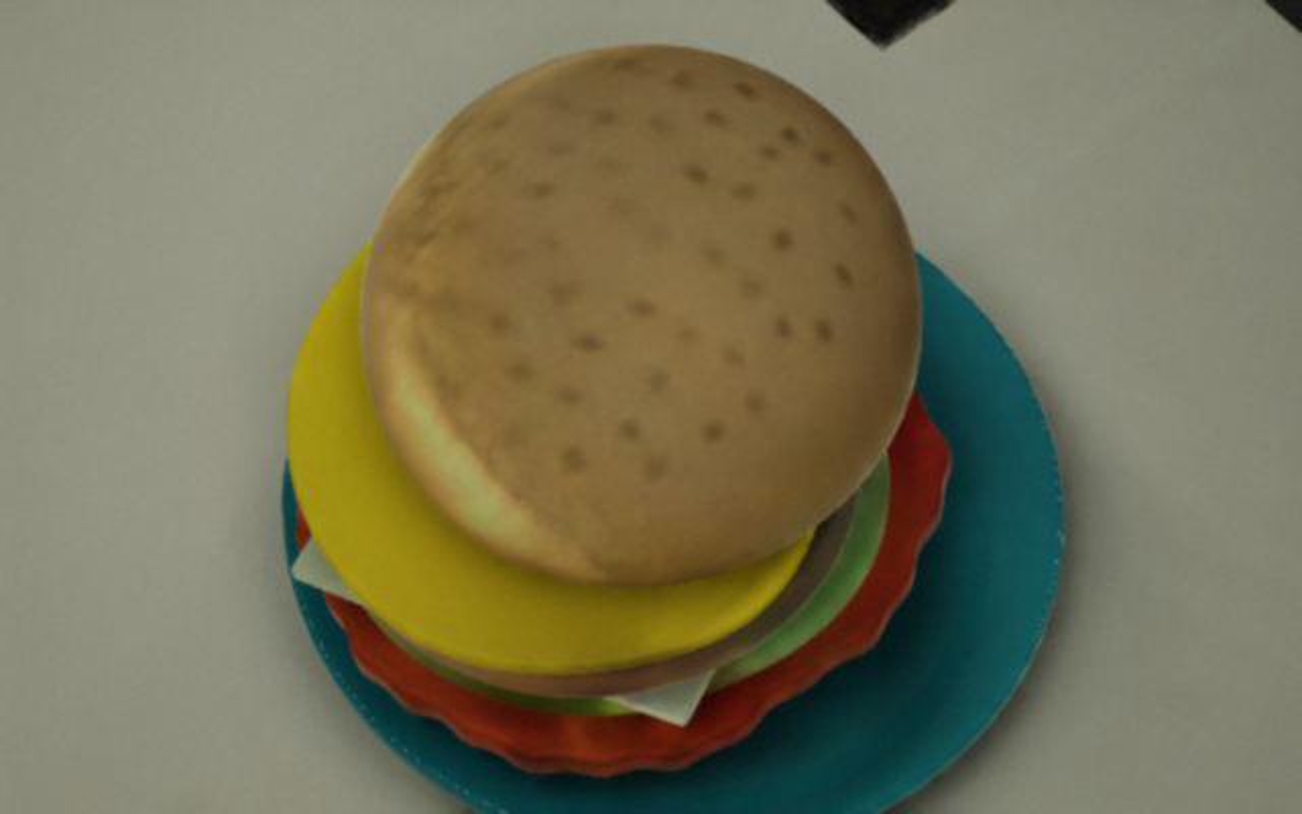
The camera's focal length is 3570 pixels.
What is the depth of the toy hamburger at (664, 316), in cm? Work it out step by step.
True span ~ 6.4 cm
Edge pixels: (360, 316), (921, 316)
Span in the image = 921 - 360 = 561 px
Distance from the camera = focal length * true span / span in the image = 3570 * 6.4 / 561 = 40.7 cm
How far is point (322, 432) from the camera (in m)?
0.42
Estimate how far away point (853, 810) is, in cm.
43.4
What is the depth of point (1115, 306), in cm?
48.4
